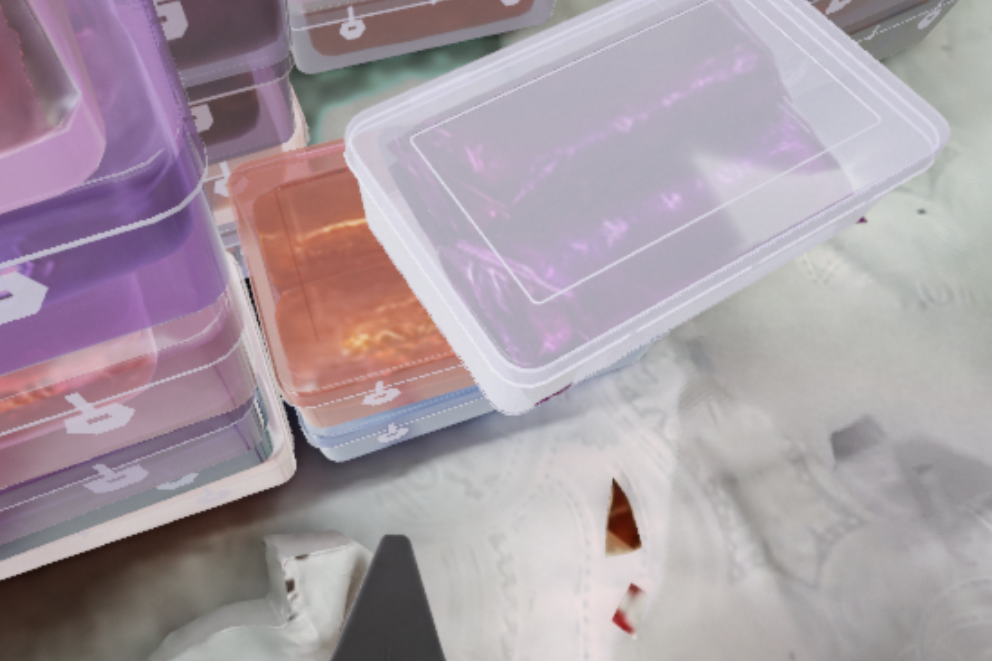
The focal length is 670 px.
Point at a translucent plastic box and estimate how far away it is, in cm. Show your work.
Location: (533, 181)
Opposite edges: (406, 282), (845, 33)
Apparent span = sqrt((845 - 406)^2 + (282 - 33)^2) = 505 px
Real span: about 16.0 cm
Depth = focal length * real span / apparent span = 670 * 16.0 / 505 = 21.2 cm
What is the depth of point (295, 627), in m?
0.208
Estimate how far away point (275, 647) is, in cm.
21.6
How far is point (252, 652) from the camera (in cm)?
22.0
